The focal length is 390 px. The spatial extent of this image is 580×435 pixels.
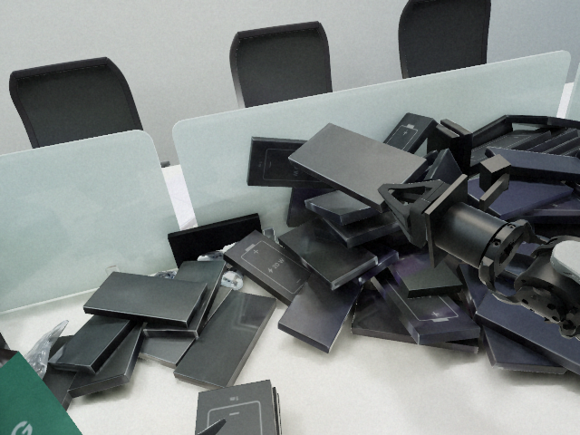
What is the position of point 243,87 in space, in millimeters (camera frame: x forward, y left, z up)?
(1677, 203, 565)

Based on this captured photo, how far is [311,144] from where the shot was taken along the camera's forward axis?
1.998 ft

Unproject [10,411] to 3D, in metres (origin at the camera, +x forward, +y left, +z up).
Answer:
(0.367, 0.265, -0.185)

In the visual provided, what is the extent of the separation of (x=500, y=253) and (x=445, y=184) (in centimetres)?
10.0

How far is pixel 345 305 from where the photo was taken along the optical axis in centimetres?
63.4

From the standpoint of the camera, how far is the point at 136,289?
0.695m

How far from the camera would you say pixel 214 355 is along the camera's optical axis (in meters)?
0.607

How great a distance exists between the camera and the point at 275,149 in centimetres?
74.2

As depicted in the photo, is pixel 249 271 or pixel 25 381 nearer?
pixel 25 381

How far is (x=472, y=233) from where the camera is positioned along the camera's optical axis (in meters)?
0.396

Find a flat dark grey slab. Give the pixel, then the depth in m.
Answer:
[336,153], 0.574 m

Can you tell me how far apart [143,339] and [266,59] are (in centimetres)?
136.1

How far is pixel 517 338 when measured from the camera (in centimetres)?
53.5

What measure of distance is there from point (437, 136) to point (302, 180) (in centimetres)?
28.8

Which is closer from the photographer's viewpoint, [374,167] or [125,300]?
[374,167]

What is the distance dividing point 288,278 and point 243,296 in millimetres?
90

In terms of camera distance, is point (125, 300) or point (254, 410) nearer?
point (254, 410)

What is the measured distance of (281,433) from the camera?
474 mm
